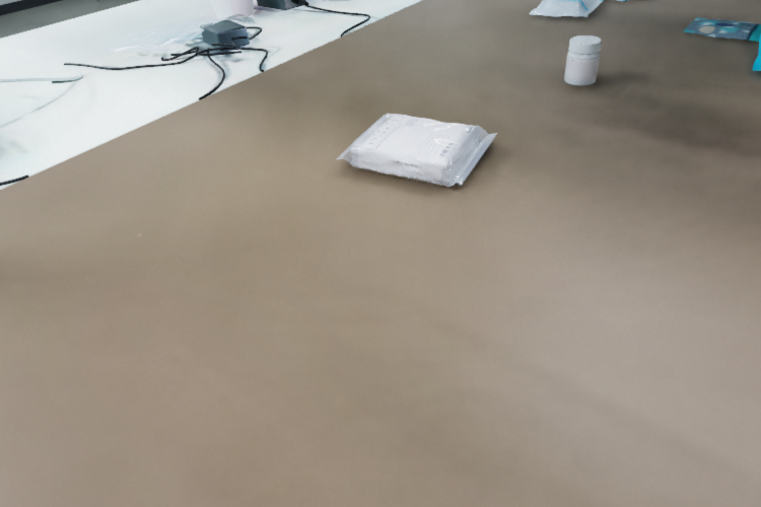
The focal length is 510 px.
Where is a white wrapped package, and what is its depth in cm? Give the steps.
Pixel: (427, 142)
Edge pixels: (356, 139), (479, 158)
Size in pixels = sqrt((479 - 356)^2 + (158 - 139)^2) = 124 px
Real size: about 11.0 cm
Distance from the camera = focal length * real size / size in pixels = 510 * 11.0 / 124 = 45.2 cm
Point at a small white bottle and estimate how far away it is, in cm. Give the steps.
Pixel: (575, 63)
Edge pixels: (579, 86), (586, 35)
Size in pixels = sqrt((586 - 579)^2 + (86 - 35)^2) = 51 px
Real size: about 5.6 cm
Distance from the camera = focal length * real size / size in pixels = 510 * 5.6 / 51 = 56.0 cm
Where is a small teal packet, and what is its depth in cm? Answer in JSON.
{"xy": [713, 26], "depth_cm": 67.3}
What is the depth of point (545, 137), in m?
0.485
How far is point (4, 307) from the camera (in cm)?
35.7
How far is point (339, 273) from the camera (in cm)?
35.4
